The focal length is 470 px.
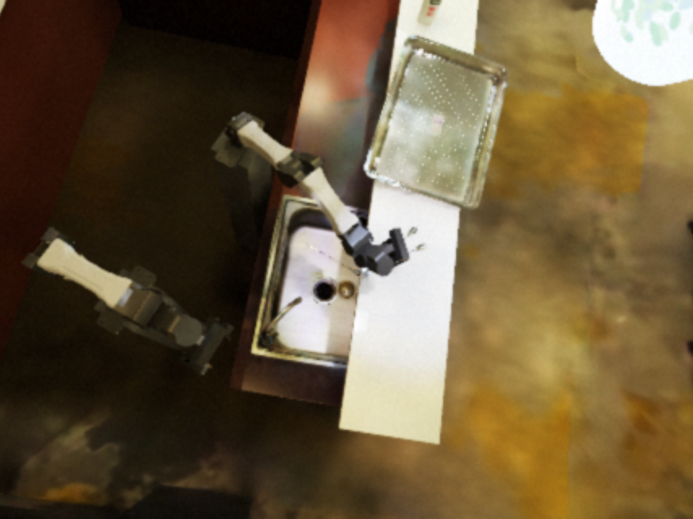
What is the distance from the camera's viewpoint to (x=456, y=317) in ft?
8.339

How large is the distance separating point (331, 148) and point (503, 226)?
1322 mm

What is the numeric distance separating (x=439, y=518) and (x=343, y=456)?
0.537 metres

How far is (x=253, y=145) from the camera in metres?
1.376

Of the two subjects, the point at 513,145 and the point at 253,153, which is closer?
the point at 253,153

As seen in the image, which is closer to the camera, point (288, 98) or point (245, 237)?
point (245, 237)

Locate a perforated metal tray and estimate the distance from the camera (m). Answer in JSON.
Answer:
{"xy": [463, 156], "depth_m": 1.645}

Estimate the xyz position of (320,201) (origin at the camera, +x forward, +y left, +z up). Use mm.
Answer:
(1262, 70, 154)

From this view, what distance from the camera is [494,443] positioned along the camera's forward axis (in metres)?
2.390

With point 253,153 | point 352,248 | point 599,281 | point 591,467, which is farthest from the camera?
point 599,281

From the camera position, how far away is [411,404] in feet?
4.587

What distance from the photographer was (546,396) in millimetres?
2491

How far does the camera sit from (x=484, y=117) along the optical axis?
170.1 centimetres

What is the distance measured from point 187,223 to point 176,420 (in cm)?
99.5

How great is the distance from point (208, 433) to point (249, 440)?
0.635ft

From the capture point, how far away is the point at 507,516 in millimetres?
2305

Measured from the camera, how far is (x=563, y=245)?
2.744m

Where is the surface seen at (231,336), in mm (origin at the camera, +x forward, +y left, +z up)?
(2354, 580, -386)
